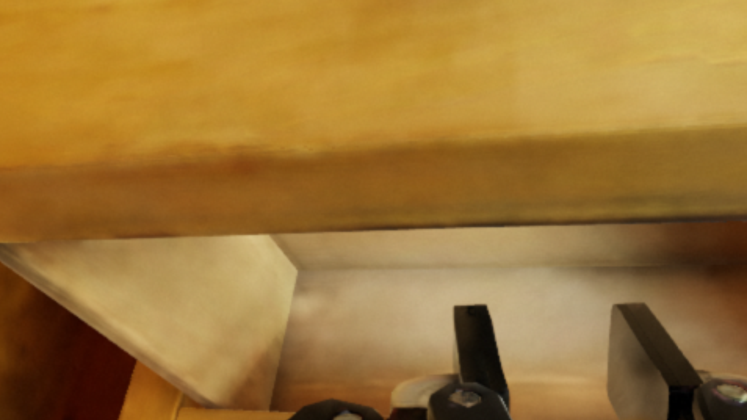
left/right distance from the fingertips to the spot at pixel 492,238
(Unit: cm)
=> Left by 0.3 cm
Operator here: in the gripper camera, should I jog up or down to aim at the spot at pixel 108,271?
=> Up
Relative move from jaws to the spot at pixel 177,278 (cm)?
=> Left by 8.7 cm; up by 0.2 cm; forward by 3.6 cm
The spot at pixel 492,238 is how far from the camera (cm)?
=> 23.7 cm
